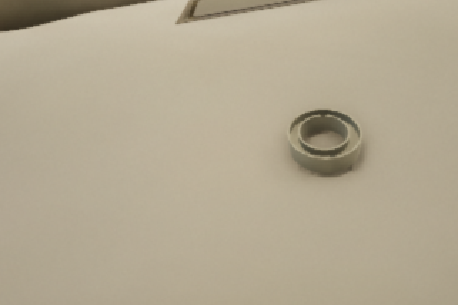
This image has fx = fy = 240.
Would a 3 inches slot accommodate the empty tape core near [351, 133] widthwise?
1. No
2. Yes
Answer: 2
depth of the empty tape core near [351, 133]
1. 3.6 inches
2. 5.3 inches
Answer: 2
